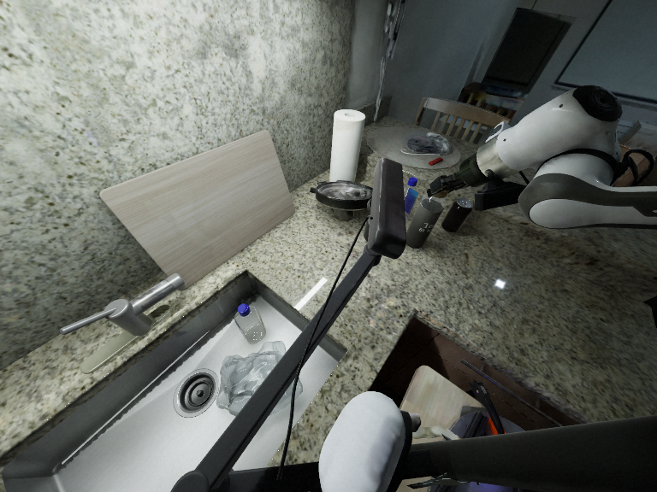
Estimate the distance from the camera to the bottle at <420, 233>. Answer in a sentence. The depth is 74.3 cm.
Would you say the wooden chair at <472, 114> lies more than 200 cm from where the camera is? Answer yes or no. No.
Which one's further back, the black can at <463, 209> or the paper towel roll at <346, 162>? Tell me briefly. The paper towel roll, I'd say.
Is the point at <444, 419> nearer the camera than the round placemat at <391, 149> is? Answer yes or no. Yes.
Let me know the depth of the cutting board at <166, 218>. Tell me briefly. Looks like 56.7 cm.
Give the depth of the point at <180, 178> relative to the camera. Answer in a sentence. The camera is 56.9 cm from the point at <180, 178>.
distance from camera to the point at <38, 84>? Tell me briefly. Estimated at 35.2 cm.
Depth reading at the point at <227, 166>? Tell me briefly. About 65.0 cm from the camera.
